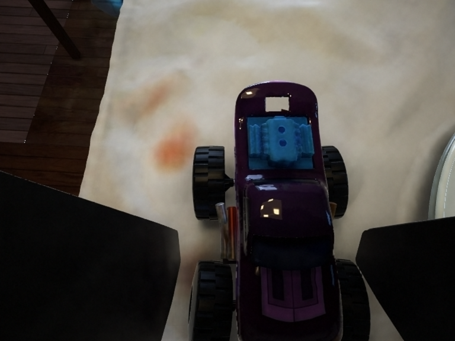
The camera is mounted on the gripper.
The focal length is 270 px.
Looking at the image, is the plate at <431, 212> situated on the gripper's left or right? Answer: right
Q: in the tool frame, how should the end effector translate to align with pixel <215, 186> in cm? Answer: 1.6 to the left, then 1.1 up
how much to nudge the hand left or right for pixel <376, 200>
Use cm. Answer: 5.1 to the right
